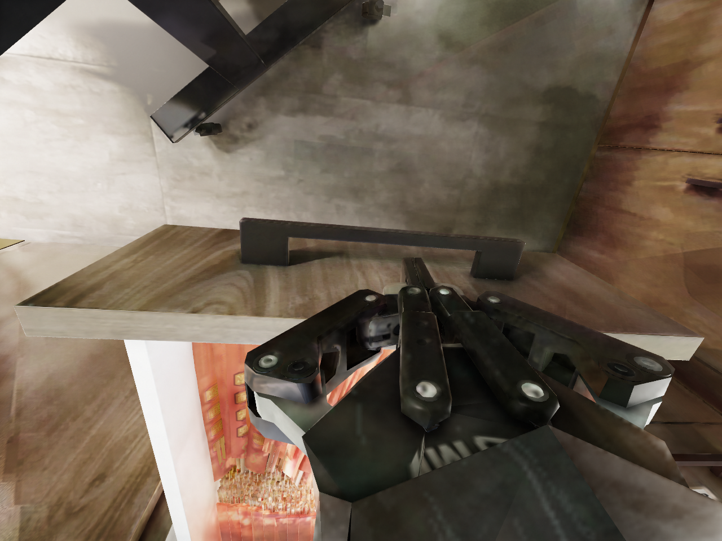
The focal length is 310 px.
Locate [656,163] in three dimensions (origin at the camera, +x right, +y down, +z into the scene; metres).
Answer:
(0.659, -0.239, 0.682)

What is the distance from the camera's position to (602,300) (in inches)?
9.34

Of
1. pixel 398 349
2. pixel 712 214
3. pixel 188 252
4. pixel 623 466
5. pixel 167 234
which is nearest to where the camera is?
pixel 623 466

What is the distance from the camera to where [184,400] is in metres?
0.262

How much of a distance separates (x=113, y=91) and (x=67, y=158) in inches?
9.51

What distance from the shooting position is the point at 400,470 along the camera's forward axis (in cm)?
6.0

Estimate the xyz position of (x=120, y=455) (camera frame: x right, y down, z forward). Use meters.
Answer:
(-0.276, 0.213, 0.351)

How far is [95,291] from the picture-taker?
177mm

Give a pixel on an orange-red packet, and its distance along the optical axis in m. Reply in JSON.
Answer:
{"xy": [220, 376], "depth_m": 0.304}

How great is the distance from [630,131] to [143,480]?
1.130 meters

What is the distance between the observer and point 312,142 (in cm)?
88.3

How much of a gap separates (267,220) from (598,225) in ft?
3.042

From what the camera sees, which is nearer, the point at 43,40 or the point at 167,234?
the point at 167,234

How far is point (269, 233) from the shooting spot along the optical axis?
0.223 metres

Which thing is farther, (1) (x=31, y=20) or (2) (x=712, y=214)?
(2) (x=712, y=214)

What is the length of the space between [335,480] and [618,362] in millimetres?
86

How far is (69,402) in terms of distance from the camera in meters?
0.405

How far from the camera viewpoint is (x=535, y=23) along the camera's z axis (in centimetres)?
79.8
